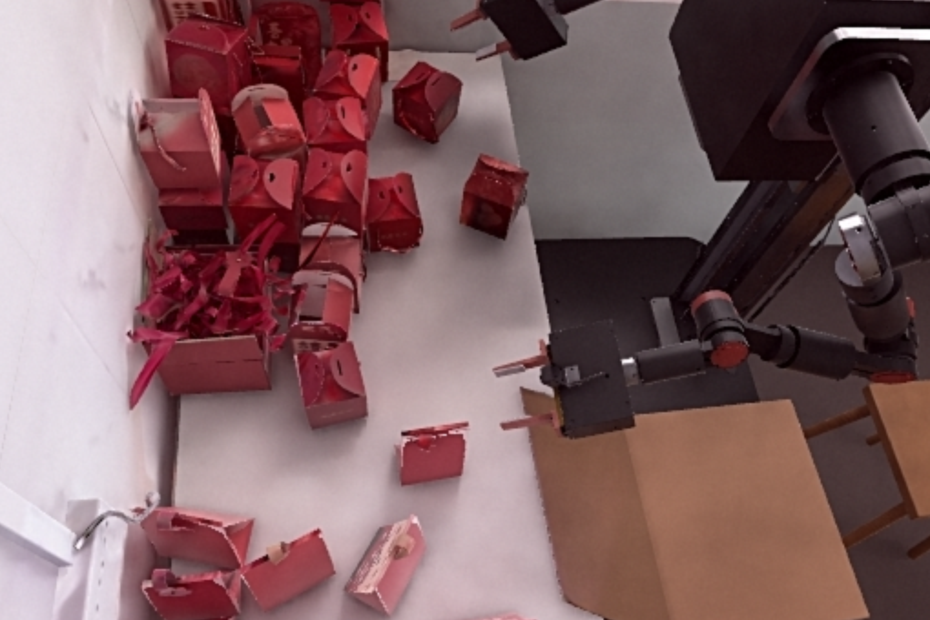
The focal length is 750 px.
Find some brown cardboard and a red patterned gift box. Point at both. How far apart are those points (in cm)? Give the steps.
Brown cardboard: at (582, 471), depth ≈ 115.6 cm
Red patterned gift box: at (504, 197), depth ≈ 125.4 cm
Difference in the image plane ≈ 46.1 cm
Depth difference = 125.4 - 115.6 = 9.8 cm
Straight-line distance = √(difference in the image plane² + depth difference²) = √(46.1² + 9.8²) = 47.1 cm
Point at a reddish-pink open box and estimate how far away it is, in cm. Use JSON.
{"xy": [214, 365], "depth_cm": 105.5}
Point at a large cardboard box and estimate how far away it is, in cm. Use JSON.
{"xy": [724, 553], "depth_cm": 113.4}
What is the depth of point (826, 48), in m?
0.801
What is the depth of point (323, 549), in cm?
95.4
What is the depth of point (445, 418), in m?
1.169
